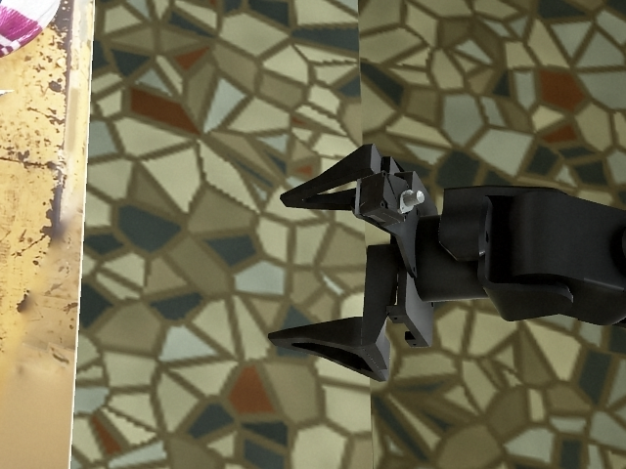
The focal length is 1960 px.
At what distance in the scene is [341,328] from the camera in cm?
124.7

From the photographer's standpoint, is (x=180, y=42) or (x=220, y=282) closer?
(x=220, y=282)

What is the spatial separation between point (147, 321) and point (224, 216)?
17.6 centimetres

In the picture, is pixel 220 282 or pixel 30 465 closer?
pixel 30 465

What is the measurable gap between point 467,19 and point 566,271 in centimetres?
131.5

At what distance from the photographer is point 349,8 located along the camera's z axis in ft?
8.034

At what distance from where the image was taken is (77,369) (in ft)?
6.702

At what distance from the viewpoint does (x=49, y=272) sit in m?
1.201

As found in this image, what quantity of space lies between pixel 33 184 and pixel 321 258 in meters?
1.010

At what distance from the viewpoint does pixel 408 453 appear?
6.952 feet

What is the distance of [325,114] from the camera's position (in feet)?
7.681

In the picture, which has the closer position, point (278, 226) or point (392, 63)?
point (278, 226)

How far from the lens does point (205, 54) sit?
91.81 inches

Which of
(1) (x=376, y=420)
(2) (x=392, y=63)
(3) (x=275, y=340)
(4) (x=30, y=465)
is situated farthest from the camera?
(2) (x=392, y=63)

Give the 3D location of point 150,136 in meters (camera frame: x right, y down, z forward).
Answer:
(-0.186, -0.112, 2.239)

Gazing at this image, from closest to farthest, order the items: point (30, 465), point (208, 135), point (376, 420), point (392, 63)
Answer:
point (30, 465) < point (376, 420) < point (208, 135) < point (392, 63)

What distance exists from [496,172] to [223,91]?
0.349m

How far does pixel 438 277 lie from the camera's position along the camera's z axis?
1.255m

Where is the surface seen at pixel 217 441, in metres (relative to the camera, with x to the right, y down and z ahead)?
(-0.100, 0.217, 2.051)

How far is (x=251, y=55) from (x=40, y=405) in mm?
1249

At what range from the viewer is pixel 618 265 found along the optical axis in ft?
4.080

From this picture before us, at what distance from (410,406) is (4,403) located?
105.4 centimetres

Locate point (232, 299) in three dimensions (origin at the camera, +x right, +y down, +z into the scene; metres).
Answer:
(-0.089, 0.072, 2.154)
